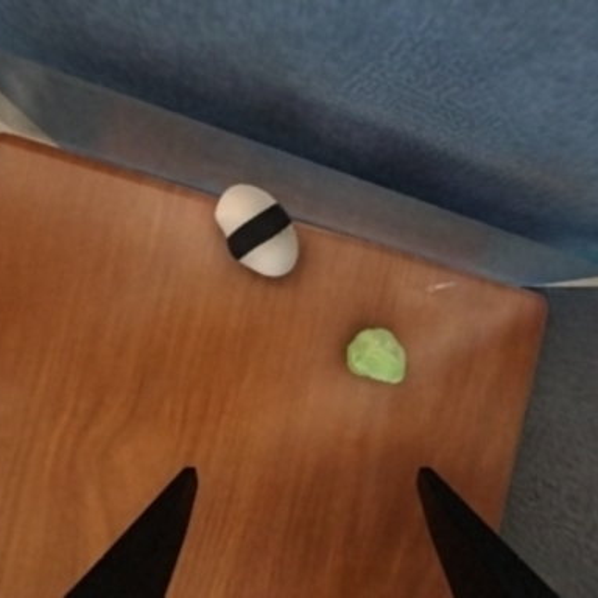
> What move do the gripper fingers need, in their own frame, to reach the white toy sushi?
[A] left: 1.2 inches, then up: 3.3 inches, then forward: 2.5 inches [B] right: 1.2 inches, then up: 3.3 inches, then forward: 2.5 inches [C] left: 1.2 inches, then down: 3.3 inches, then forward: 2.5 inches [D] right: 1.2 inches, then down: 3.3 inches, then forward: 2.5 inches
A
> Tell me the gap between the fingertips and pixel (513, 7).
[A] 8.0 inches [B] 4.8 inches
A
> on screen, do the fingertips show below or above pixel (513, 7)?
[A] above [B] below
B
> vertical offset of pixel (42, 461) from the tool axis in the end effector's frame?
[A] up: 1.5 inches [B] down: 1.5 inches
B
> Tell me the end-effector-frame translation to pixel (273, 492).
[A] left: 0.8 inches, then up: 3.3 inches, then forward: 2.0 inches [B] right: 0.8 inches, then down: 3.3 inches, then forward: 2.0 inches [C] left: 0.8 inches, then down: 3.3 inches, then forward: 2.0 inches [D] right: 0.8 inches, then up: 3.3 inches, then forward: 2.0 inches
C
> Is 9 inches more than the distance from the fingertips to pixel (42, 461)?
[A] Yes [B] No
A
